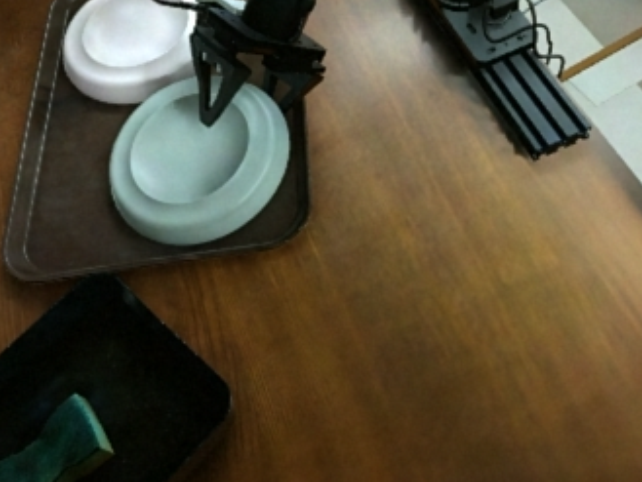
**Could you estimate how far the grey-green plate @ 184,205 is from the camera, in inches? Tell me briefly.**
The grey-green plate @ 184,205 sits 25.5 inches from the camera.

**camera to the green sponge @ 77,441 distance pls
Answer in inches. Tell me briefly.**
Seen from the camera, the green sponge @ 77,441 lies at a depth of 22.2 inches.

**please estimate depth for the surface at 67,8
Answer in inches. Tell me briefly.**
Along the camera's viewing axis, the surface at 67,8 is 33.2 inches out.

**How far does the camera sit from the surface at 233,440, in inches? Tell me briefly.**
The surface at 233,440 appears at a camera distance of 22.6 inches.

